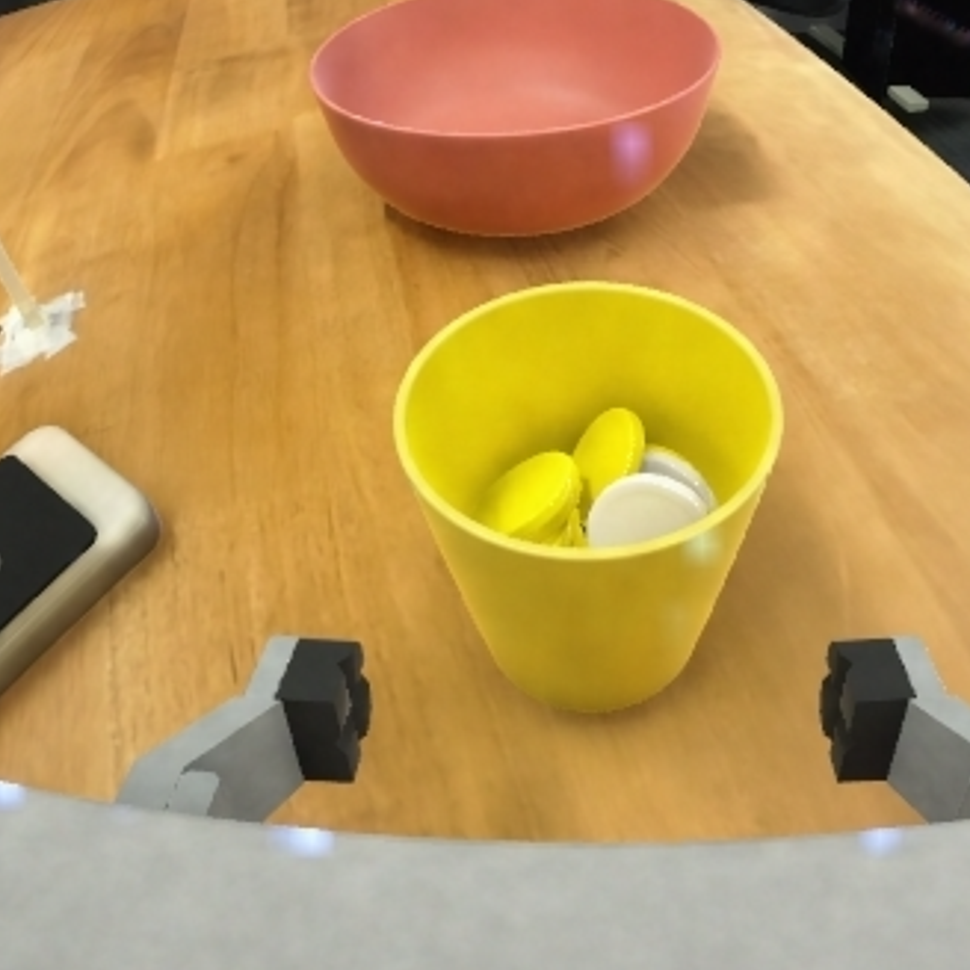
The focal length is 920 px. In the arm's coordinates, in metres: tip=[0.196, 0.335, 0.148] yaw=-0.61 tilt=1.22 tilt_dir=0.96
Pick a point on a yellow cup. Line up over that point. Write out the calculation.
Yellow cup: at (669, 353)
Spot straight below the gripper: (597, 826)
Offset right in the picture ≈ 0.017 m
Offset up in the picture ≈ 0.086 m
Picture right, in the arm's axes = (cos(yaw), sin(yaw)) = (cos(-0.61), sin(-0.61)) = (0.820, -0.573)
Picture up, in the arm's axes = (-sin(yaw), cos(yaw)) = (0.573, 0.820)
Move = offset right · picture right + offset up · picture up = 0.017 · (0.820, -0.573) + 0.086 · (0.573, 0.820) = (0.063, 0.061) m
New position = tip + move = (0.196, 0.335) + (0.063, 0.061) = (0.259, 0.396) m
Distance to move = √(0.063² + 0.061²) = 0.088 m
Already lined up (within 0.02 m)? 0.088 ≥ 0.02, so no
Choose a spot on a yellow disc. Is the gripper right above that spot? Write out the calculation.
Yellow disc: at (519, 504)
Spot straight below the gripper: (597, 826)
Offset right in the picture ≈ -0.018 m
Offset up in the picture ≈ 0.061 m
Picture right, in the arm's axes = (cos(yaw), sin(yaw)) = (cos(-0.61), sin(-0.61)) = (0.820, -0.573)
Picture up, in the arm's axes = (-sin(yaw), cos(yaw)) = (0.573, 0.820)
Move = offset right · picture right + offset up · picture up = -0.018 · (0.820, -0.573) + 0.061 · (0.573, 0.820) = (0.020, 0.060) m
New position = tip + move = (0.196, 0.335) + (0.020, 0.060) = (0.216, 0.395) m
Distance to move = √(0.020² + 0.060²) = 0.063 m
Lined up (within 0.02 m)? 0.063 ≥ 0.02, so no
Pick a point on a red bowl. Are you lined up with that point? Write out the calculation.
Red bowl: at (527, 84)
Spot straight below the gripper: (597, 826)
Offset right in the picture ≈ -0.034 m
Offset up in the picture ≈ 0.353 m
Picture right, in the arm's axes = (cos(yaw), sin(yaw)) = (cos(-0.61), sin(-0.61)) = (0.820, -0.573)
Picture up, in the arm's axes = (-sin(yaw), cos(yaw)) = (0.573, 0.820)
Move = offset right · picture right + offset up · picture up = -0.034 · (0.820, -0.573) + 0.353 · (0.573, 0.820) = (0.174, 0.309) m
New position = tip + move = (0.196, 0.335) + (0.174, 0.309) = (0.370, 0.644) m
Distance to move = √(0.174² + 0.309²) = 0.355 m
Lined up (within 0.02 m)? 0.355 ≥ 0.02, so no
